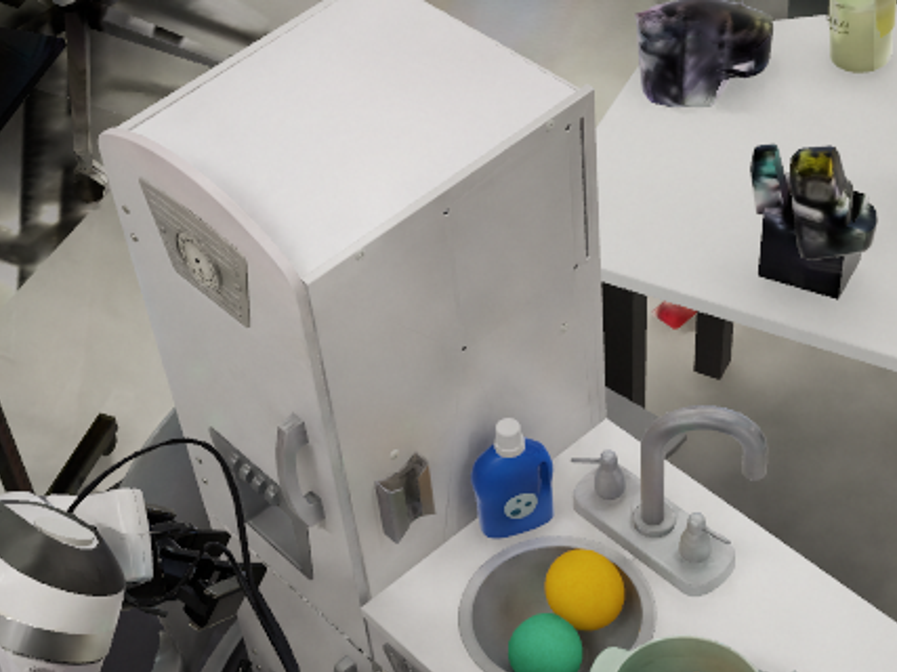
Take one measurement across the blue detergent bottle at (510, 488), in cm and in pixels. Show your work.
Real size ≈ 6.9 cm
Endpoints: (475, 495), (552, 480)
Apparent size = √((552 - 475)² + (495 - 480)²) = 78 px
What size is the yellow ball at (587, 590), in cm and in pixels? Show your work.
Real size ≈ 7.0 cm
Endpoints: (552, 565), (619, 614)
Apparent size = √((619 - 552)² + (614 - 565)²) = 83 px
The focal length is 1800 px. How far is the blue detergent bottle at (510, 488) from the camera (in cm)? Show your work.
Depth = focal length · real size / apparent size = 1800 · 6.9 / 78 = 159.2 cm
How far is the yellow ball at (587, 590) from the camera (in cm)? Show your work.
Depth = focal length · real size / apparent size = 1800 · 7.0 / 83 = 151.8 cm
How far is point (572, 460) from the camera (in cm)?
155.6
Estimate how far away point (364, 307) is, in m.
1.338
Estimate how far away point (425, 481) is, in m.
1.481
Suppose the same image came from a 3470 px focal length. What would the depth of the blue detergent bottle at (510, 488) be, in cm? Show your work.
Depth = focal length · real size / apparent size = 3470 · 6.9 / 78 = 307.0 cm
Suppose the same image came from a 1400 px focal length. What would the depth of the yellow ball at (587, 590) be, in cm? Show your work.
Depth = focal length · real size / apparent size = 1400 · 7.0 / 83 = 118.1 cm
